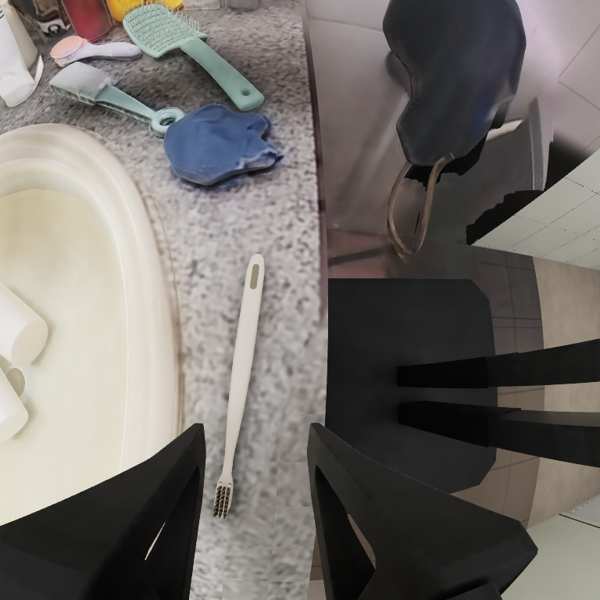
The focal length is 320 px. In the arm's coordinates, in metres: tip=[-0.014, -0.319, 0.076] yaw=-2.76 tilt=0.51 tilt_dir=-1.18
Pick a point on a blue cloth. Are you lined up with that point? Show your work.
Blue cloth: pixel (187, 146)
Where the gripper would land: (255, 407)
Gap right in the picture ≈ -0.048 m
Gap up in the picture ≈ 0.181 m
Picture right, in the arm's axes = (cos(yaw), sin(yaw)) = (cos(-2.76), sin(-2.76)) = (-0.928, -0.372)
Picture up, in the arm's axes = (-sin(yaw), cos(yaw)) = (0.372, -0.928)
Move = gap right × picture right + gap up × picture up = -0.048 × (-0.928, -0.372) + 0.181 × (0.372, -0.928) = (0.112, -0.150) m
Target = tip + move = (-0.014, -0.319) + (0.112, -0.150) = (0.098, -0.469) m
Distance to move = √(0.112² + (-0.150)²) = 0.187 m
Lined up (within 0.02 m)? 0.187 ≥ 0.02, so no
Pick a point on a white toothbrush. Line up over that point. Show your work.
White toothbrush: pixel (235, 413)
Where the gripper would land: (255, 407)
Gap right in the picture ≈ -0.013 m
Gap up in the picture ≈ -0.002 m
Picture right, in the arm's axes = (cos(yaw), sin(yaw)) = (cos(-2.76), sin(-2.76)) = (-0.928, -0.372)
Picture up, in the arm's axes = (-sin(yaw), cos(yaw)) = (0.372, -0.928)
Move = gap right × picture right + gap up × picture up = -0.013 × (-0.928, -0.372) + (-0.002) × (0.372, -0.928) = (0.011, 0.007) m
Target = tip + move = (-0.014, -0.319) + (0.011, 0.007) = (-0.003, -0.312) m
Distance to move = √(0.011² + 0.007²) = 0.013 m
Lined up before the move (within 0.02 m)? 0.013 < 0.02, so yes
